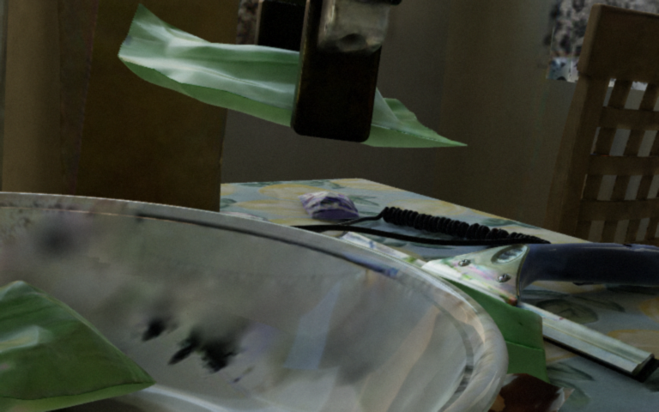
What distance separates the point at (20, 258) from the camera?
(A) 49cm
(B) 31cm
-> (A)
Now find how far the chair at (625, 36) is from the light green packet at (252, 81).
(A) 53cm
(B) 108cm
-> (B)
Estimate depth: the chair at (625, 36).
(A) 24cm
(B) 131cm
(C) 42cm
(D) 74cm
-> (B)
